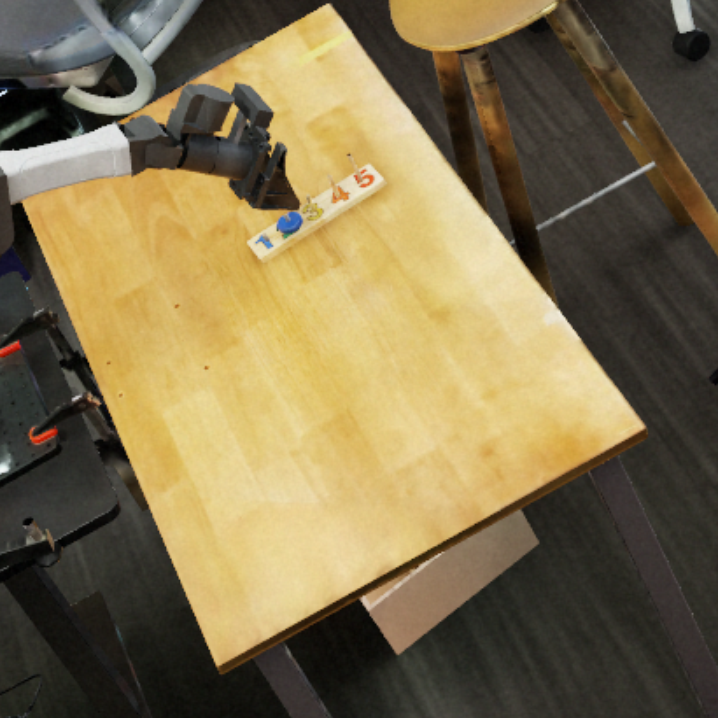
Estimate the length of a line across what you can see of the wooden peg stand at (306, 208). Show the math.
Actual size ≈ 21.5 cm
Edges: (250, 247), (371, 166)
Size in the image = √((371 − 250)² + (247 − 166)²) = 146 px
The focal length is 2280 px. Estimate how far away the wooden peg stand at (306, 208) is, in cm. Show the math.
Depth = focal length × actual size ÷ size in the image = 2280 × 21.5 ÷ 146 = 335.8 cm
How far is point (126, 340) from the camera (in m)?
3.32
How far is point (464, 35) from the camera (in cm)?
342.1
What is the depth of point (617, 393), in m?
2.82
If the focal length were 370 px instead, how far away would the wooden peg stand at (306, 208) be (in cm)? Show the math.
Depth = focal length × actual size ÷ size in the image = 370 × 21.5 ÷ 146 = 54.5 cm
